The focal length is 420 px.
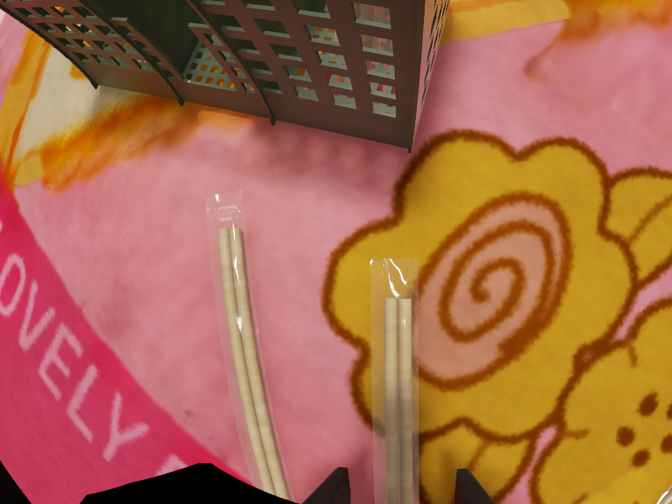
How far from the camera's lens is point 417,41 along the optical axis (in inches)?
3.37

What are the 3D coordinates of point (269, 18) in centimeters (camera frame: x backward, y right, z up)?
(-9.6, -2.0, 6.0)

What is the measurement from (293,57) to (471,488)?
0.440 feet

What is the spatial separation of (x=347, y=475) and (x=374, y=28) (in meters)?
0.122

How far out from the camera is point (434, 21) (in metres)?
0.106

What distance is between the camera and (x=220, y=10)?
0.097 meters

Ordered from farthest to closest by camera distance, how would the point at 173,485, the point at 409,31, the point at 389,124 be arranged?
the point at 389,124, the point at 409,31, the point at 173,485

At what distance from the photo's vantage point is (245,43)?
5.02 inches

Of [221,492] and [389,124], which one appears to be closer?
[221,492]

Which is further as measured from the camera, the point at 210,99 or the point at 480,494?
the point at 210,99

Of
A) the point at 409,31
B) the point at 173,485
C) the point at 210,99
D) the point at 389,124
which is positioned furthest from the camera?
the point at 210,99

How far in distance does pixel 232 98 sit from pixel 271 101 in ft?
0.068

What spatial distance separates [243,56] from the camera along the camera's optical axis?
12.8 cm

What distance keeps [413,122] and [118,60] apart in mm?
159

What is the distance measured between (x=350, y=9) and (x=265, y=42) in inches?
1.59

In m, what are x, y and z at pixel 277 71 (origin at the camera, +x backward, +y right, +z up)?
(-0.133, -0.022, 0.061)

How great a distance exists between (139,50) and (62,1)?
1.57 inches

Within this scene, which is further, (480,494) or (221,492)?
(480,494)

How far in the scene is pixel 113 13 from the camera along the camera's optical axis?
0.393 feet

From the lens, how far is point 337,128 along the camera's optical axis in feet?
0.549

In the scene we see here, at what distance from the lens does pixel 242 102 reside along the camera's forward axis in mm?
170

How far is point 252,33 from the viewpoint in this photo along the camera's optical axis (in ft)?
0.354

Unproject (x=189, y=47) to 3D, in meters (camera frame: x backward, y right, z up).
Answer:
(-0.172, -0.073, 0.092)
